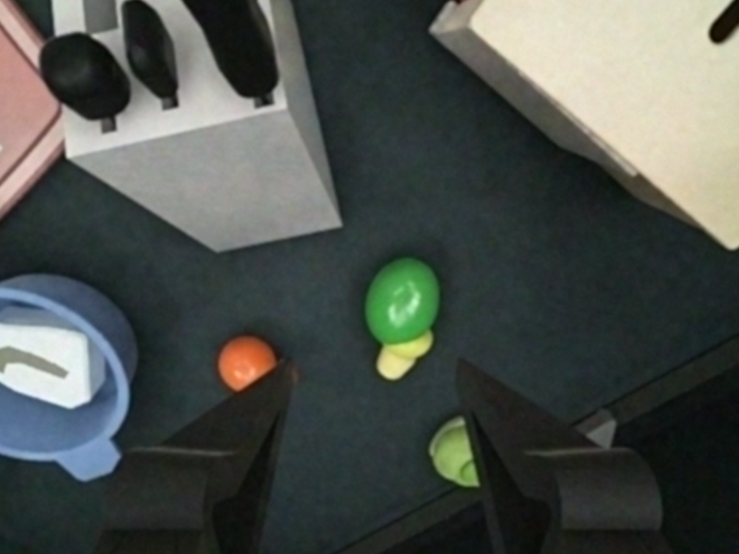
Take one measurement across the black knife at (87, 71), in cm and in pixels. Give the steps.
Physical size ≈ 2.3 cm
Edges: (65, 106), (105, 45)
Apparent size = √((105 - 65)² + (106 - 45)²) = 73 px
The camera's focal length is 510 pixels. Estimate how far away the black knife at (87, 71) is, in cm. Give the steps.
Distance = focal length × physical size / apparent size = 510 × 2.3 / 73 = 16.1 cm
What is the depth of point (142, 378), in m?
0.341
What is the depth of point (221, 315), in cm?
32.1
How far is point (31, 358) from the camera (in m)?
0.298
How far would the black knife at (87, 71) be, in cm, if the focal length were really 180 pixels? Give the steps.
Distance = focal length × physical size / apparent size = 180 × 2.3 / 73 = 5.7 cm
